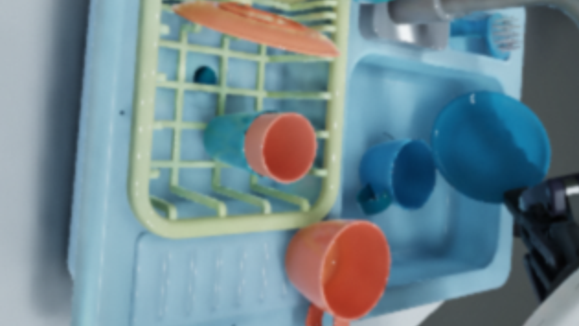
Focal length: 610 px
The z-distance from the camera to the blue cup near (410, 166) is 0.515 meters.
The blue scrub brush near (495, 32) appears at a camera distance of 0.500 meters.
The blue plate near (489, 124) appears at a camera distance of 0.505 meters.
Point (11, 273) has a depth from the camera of 0.385 meters.
